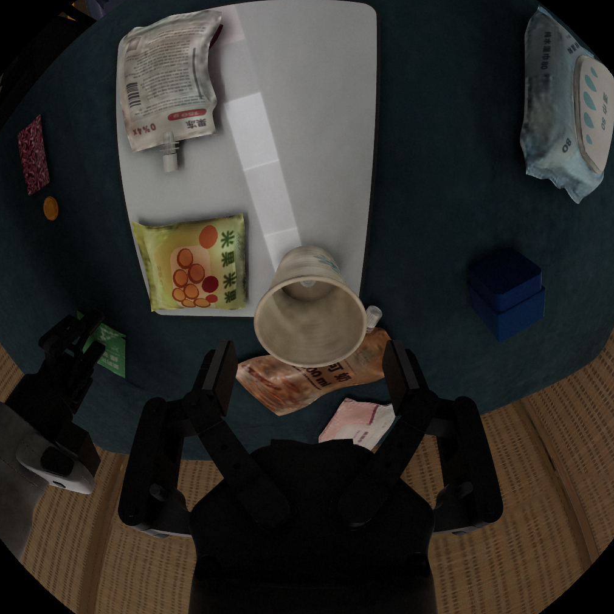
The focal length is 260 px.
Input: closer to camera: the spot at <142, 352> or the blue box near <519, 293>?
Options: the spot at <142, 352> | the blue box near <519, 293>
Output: the blue box near <519, 293>
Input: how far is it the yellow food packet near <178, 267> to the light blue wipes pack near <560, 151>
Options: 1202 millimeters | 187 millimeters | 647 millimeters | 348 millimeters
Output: 348 millimeters
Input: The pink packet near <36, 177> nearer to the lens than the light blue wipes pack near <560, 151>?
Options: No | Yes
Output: No
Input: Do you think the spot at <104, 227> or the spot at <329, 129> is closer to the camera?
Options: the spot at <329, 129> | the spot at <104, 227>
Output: the spot at <329, 129>
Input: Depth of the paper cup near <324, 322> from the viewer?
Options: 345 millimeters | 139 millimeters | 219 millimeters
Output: 219 millimeters
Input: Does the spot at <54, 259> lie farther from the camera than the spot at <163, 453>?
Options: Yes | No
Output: Yes
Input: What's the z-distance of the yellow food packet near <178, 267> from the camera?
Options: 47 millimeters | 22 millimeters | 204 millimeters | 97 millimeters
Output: 204 millimeters
